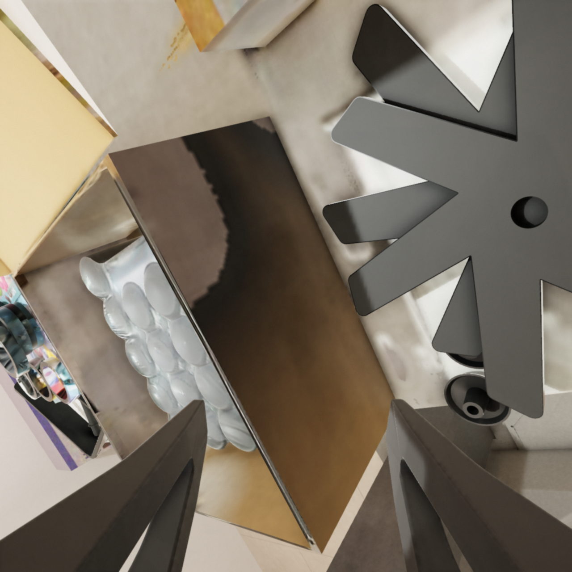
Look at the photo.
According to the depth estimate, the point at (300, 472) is 25.3 centimetres from the camera.
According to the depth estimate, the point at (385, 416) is 33.3 centimetres from the camera.
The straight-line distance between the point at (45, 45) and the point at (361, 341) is 27.4 centimetres.
